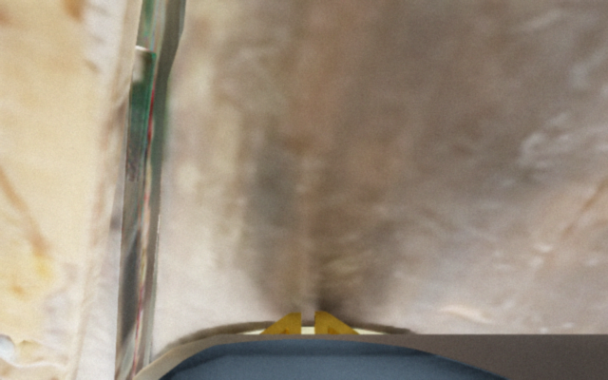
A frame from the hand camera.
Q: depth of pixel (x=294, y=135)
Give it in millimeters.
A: ~88 millimeters
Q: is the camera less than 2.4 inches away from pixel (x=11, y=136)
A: no
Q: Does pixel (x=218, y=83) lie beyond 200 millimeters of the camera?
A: no
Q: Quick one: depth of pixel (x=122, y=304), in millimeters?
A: ~126 millimeters
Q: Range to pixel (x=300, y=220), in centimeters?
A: ~10 centimeters
